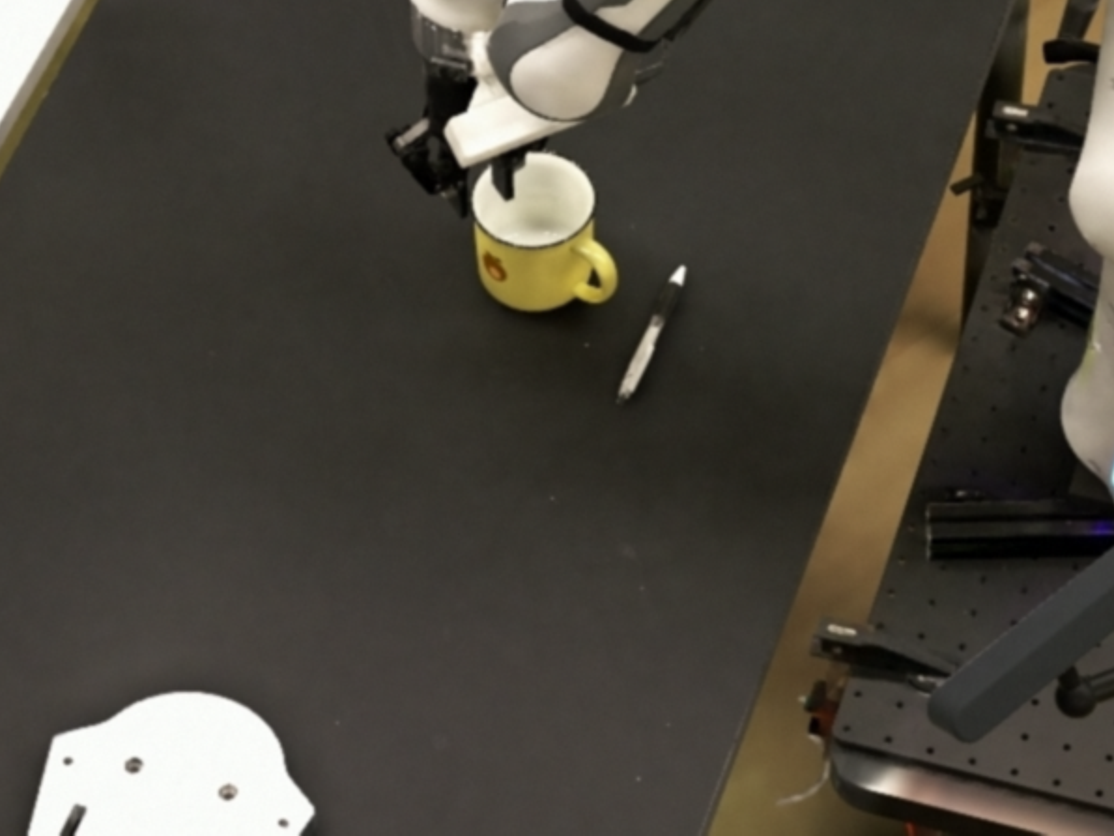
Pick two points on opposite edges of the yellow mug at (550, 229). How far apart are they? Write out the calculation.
Real size ≈ 8.9 cm
Edges: (477, 240), (592, 223)
Apparent size = √((592 - 477)² + (240 - 223)²) = 116 px
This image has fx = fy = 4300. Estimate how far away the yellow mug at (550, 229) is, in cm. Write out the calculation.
Depth = focal length × real size / apparent size = 4300 × 8.9 / 116 = 329.9 cm
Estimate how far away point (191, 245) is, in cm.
327.9
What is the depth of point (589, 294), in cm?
321.5
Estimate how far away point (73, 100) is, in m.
3.374
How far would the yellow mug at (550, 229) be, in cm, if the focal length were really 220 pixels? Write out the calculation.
Depth = focal length × real size / apparent size = 220 × 8.9 / 116 = 16.9 cm
